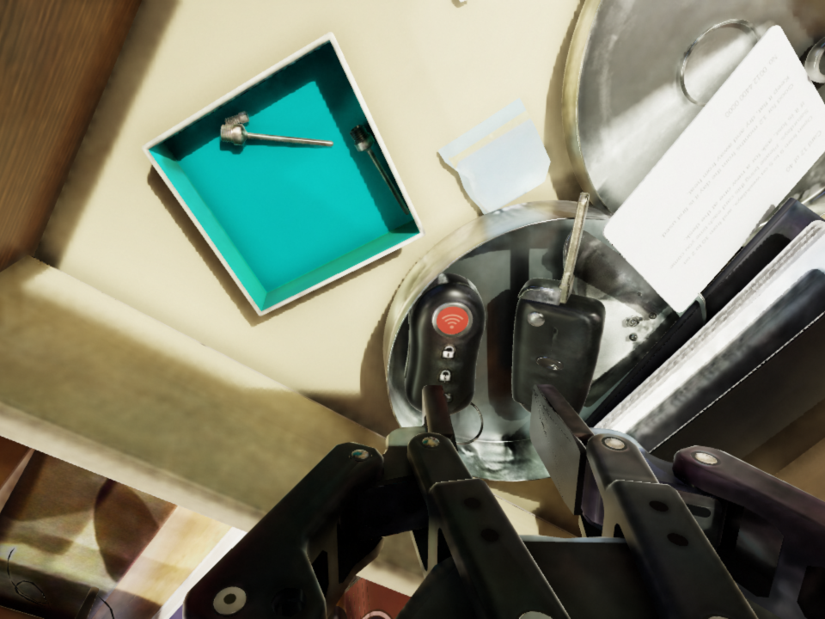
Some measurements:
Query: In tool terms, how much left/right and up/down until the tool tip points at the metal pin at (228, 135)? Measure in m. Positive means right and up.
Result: -0.090, 0.093
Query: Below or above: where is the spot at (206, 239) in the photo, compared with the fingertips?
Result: above
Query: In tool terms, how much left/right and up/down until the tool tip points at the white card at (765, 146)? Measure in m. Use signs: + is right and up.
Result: 0.097, 0.090
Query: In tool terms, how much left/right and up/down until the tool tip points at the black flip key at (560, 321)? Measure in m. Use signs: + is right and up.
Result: 0.030, 0.028
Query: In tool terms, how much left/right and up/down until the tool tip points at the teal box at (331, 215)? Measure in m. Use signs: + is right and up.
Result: -0.057, 0.066
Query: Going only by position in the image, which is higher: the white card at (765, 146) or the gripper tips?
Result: the white card at (765, 146)
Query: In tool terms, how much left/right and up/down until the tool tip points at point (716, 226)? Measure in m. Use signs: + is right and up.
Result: 0.085, 0.062
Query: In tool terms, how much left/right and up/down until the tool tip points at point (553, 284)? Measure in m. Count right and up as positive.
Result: 0.027, 0.041
